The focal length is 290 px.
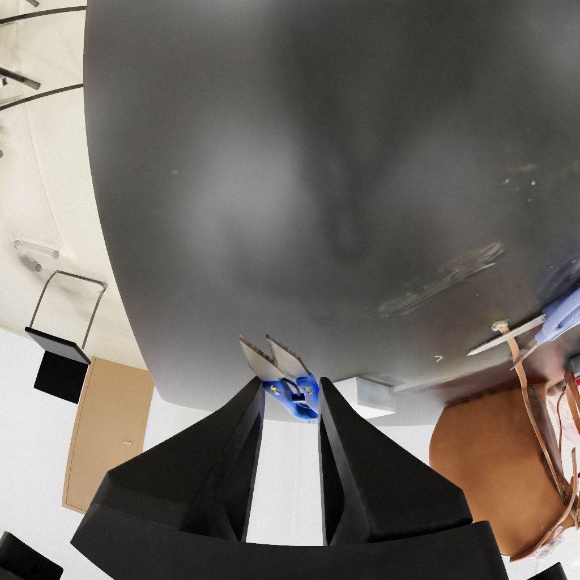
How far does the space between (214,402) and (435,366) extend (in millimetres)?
356

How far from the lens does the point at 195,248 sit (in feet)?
0.483

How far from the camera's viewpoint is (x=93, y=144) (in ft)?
0.305

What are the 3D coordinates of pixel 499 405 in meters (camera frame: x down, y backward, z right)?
(0.173, -0.335, 0.316)

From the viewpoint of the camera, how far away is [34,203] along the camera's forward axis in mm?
1183

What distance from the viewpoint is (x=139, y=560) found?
2.6 cm

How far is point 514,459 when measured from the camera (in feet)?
0.813

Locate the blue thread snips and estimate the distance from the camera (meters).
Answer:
(288, 361), 0.088 meters

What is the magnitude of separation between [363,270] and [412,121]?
3.40 inches

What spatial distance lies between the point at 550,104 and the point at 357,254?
119 millimetres

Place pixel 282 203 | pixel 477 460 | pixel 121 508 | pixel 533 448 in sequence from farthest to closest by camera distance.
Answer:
1. pixel 477 460
2. pixel 533 448
3. pixel 282 203
4. pixel 121 508

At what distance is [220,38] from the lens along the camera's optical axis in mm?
65

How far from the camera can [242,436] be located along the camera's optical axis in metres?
0.071

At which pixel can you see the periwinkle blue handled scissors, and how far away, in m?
(571, 305), 0.136 m

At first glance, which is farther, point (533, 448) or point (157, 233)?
point (533, 448)

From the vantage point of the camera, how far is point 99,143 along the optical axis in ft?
0.305

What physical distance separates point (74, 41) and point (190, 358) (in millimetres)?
1217

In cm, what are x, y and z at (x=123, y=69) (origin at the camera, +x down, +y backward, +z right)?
(-7.7, -6.9, -5.8)

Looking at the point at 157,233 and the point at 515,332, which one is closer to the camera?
the point at 157,233
